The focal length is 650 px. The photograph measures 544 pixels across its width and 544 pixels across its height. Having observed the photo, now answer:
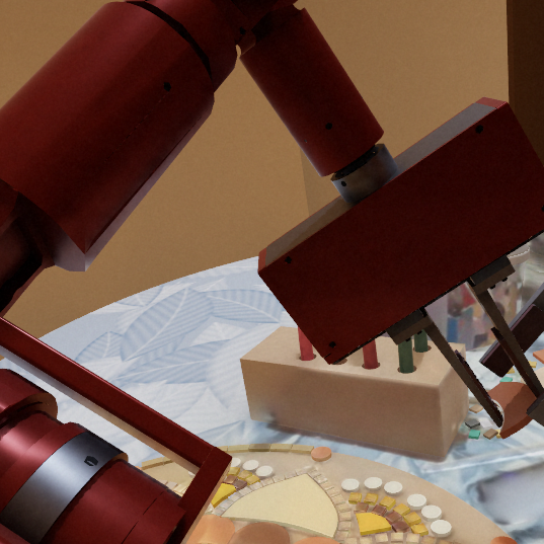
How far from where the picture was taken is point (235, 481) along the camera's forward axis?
0.571 metres

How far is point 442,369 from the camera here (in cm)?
57.4

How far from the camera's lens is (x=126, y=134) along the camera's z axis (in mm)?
238

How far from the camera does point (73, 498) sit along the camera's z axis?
0.177 m

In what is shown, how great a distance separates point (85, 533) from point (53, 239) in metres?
0.110

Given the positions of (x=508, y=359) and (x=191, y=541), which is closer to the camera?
(x=508, y=359)

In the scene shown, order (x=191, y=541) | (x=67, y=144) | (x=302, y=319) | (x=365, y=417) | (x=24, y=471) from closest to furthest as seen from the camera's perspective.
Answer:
(x=24, y=471), (x=67, y=144), (x=302, y=319), (x=191, y=541), (x=365, y=417)

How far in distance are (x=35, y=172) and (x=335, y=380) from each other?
432 millimetres

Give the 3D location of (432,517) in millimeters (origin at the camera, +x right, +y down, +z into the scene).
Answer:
(122, 186, 484)

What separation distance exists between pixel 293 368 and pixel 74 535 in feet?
1.523

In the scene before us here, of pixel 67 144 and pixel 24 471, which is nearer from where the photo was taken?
pixel 24 471

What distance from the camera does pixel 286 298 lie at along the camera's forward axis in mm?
379

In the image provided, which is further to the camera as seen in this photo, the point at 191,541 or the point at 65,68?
the point at 191,541

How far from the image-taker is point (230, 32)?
0.896 ft

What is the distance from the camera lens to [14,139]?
0.223m

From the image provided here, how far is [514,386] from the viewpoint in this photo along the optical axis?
0.435m

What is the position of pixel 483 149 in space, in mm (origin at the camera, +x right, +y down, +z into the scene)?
(114, -66, 352)

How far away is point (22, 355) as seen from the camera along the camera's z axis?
0.684ft

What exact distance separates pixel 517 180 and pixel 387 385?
26.8 cm

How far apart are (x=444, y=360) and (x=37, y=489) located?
47.1 cm

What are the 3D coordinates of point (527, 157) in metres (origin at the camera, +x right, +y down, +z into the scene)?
(0.138, -0.062, 0.353)

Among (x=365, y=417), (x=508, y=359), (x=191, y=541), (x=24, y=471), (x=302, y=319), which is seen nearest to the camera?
(x=24, y=471)

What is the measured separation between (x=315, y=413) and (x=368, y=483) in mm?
113
